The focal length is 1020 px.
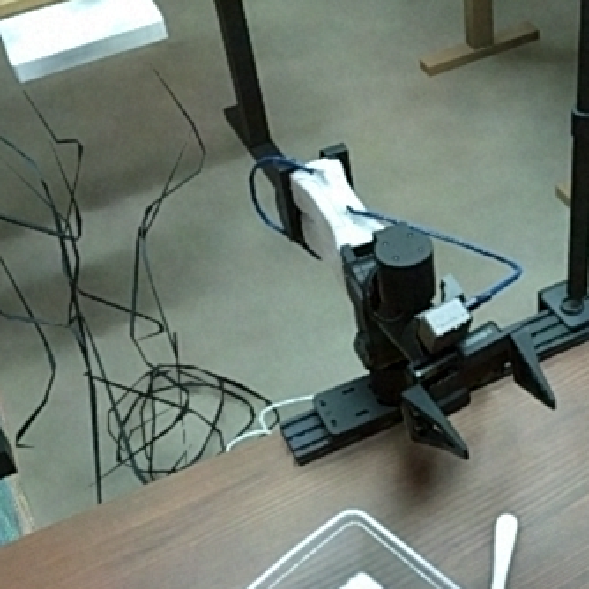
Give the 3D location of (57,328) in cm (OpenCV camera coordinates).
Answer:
(-59.6, 8.8, 261.5)

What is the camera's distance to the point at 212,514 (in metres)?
1.160

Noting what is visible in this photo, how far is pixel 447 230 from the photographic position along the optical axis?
2664 mm

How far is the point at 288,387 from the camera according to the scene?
233.7 cm

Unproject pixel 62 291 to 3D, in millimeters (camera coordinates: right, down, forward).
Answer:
(-606, -6, 2721)

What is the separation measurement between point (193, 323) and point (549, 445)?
1500 mm

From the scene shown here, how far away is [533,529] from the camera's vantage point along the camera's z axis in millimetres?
1074

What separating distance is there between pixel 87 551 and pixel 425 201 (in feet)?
5.911

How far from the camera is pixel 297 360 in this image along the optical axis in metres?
2.396

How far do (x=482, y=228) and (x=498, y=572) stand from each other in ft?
5.579

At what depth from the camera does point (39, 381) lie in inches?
97.68

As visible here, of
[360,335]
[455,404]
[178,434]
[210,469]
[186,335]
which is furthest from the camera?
[186,335]

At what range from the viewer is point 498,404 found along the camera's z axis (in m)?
1.211

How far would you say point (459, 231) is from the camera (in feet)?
8.697

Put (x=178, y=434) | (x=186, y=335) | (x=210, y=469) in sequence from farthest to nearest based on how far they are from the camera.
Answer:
(x=186, y=335), (x=178, y=434), (x=210, y=469)

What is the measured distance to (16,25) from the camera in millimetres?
2099

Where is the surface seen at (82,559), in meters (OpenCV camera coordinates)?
(-0.237, 0.296, 1.143)

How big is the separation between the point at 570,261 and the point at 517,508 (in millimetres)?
314

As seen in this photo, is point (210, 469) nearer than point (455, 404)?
No

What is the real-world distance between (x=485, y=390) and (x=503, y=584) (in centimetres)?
27.5

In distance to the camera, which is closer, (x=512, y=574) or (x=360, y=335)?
(x=512, y=574)

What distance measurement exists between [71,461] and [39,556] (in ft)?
3.744
